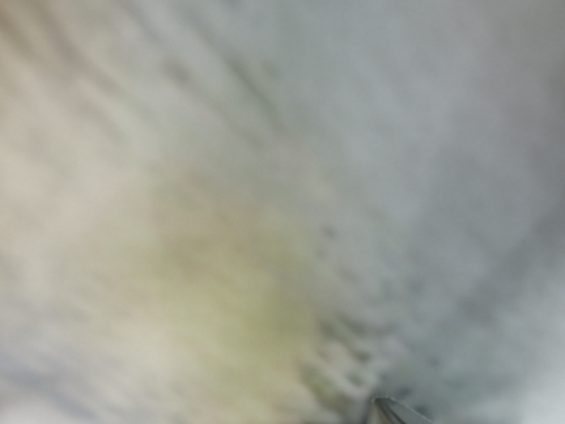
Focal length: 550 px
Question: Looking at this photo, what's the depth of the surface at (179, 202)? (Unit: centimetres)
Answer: That's 7.7 cm.

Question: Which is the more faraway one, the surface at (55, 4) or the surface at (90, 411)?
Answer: The surface at (90, 411), I'd say.

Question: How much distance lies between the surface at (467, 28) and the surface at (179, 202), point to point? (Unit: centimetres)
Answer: Around 4.1 cm.

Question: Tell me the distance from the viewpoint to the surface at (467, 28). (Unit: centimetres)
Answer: I'd estimate 7.7 cm.

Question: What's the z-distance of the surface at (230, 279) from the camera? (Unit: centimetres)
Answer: Maybe 8.5 cm.

